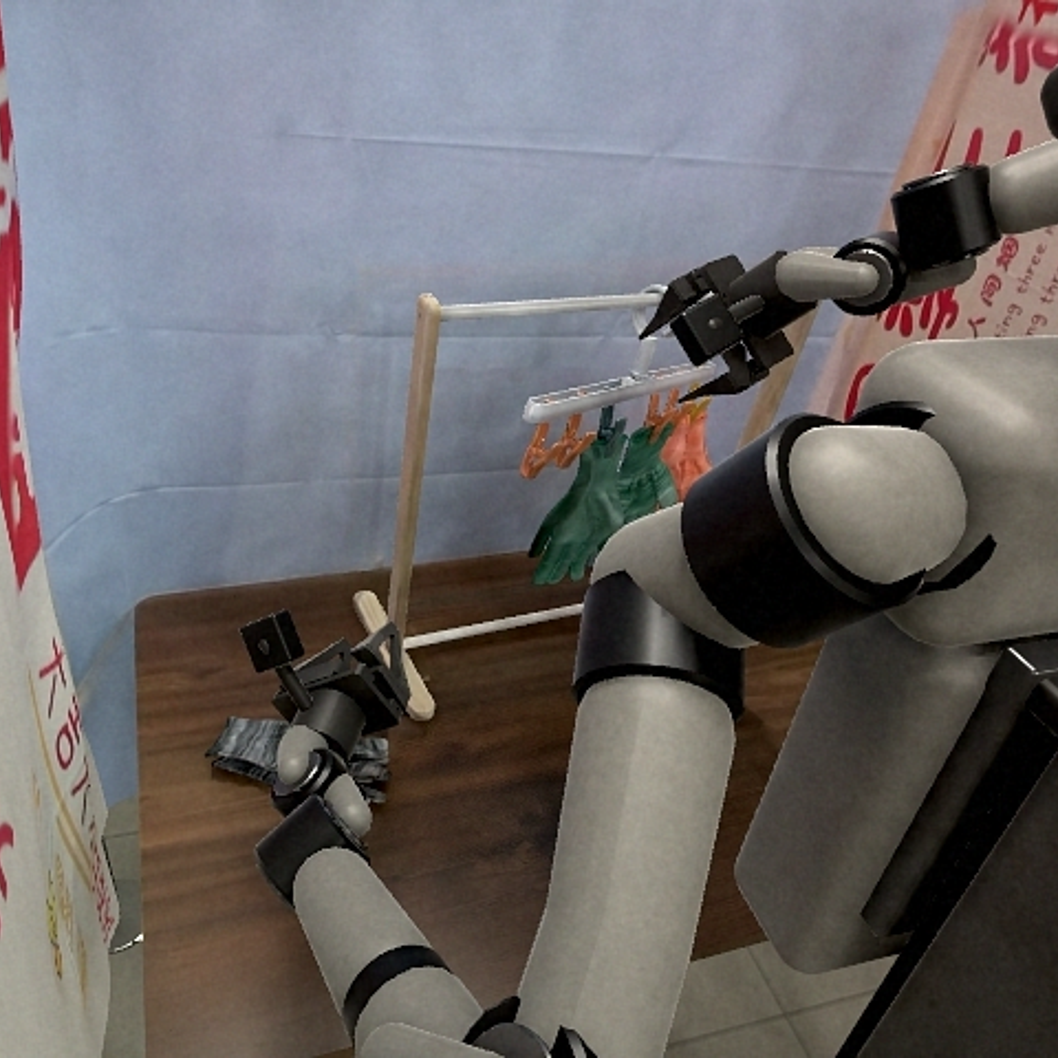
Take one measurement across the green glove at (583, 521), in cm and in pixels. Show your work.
Actual size ≈ 16.8 cm
Opposite edges: (548, 583), (621, 455)
Size in pixels = √((621 − 548)² + (583 − 455)²) = 147 px
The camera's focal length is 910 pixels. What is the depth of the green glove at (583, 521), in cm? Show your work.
Depth = focal length × actual size ÷ size in pixels = 910 × 16.8 ÷ 147 = 104.0 cm
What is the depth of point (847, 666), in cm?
50.8
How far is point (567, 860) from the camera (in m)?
0.417
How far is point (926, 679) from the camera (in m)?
0.454
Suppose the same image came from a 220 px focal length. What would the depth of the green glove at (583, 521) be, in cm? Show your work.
Depth = focal length × actual size ÷ size in pixels = 220 × 16.8 ÷ 147 = 25.1 cm
